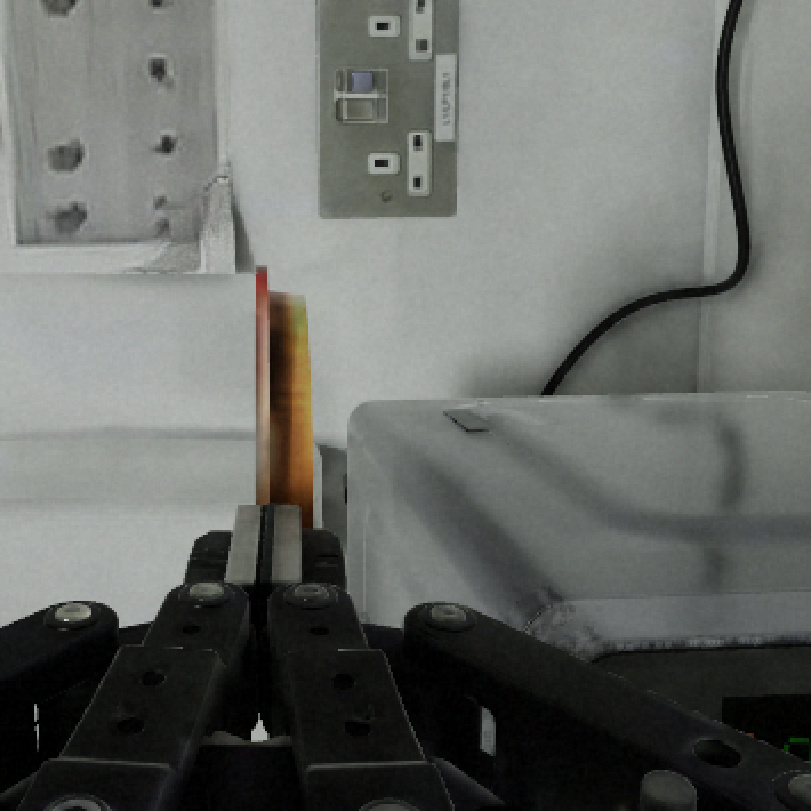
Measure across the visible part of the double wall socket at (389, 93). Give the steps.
Real size ~ 8.6 cm
Edges: (317, 93), (458, 93)
Size in pixels = 458 - 317 = 141 px
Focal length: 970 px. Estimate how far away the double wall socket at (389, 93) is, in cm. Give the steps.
Depth = focal length * real size / size in pixels = 970 * 8.6 / 141 = 59.2 cm
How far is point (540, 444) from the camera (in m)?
0.348
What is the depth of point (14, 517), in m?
0.474
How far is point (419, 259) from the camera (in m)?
0.602
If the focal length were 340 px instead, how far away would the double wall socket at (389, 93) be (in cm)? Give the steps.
Depth = focal length * real size / size in pixels = 340 * 8.6 / 141 = 20.7 cm
